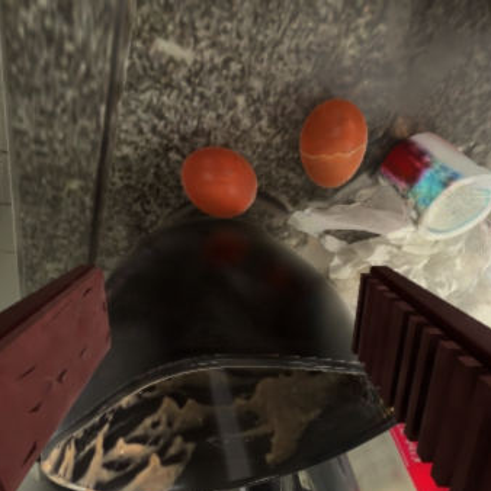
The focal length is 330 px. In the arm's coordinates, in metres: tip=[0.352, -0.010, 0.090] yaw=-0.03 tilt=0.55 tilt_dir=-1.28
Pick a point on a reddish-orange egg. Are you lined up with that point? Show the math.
Reddish-orange egg: pixel (202, 173)
Going straight down, the gripper lands at: (177, 72)
Error right in the image ~ 0.007 m
Error up in the image ~ -0.047 m
Image right, in the arm's axes = (cos(yaw), sin(yaw)) = (cos(-0.03), sin(-0.03)) = (1.000, -0.030)
Image up, in the arm's axes = (-sin(yaw), cos(yaw)) = (0.030, 1.000)
Move = error right * image right + error up * image up = 0.007 * (1.000, -0.030) + (-0.047) * (0.030, 1.000) = (0.006, -0.047) m
Goal = tip + move = (0.352, -0.010) + (0.006, -0.047) = (0.358, -0.057) m
Length of the move = sqrt(0.006**2 + (-0.047)**2) = 0.047 m
Lined up (within 0.02 m)? 0.047 >= 0.02, so no
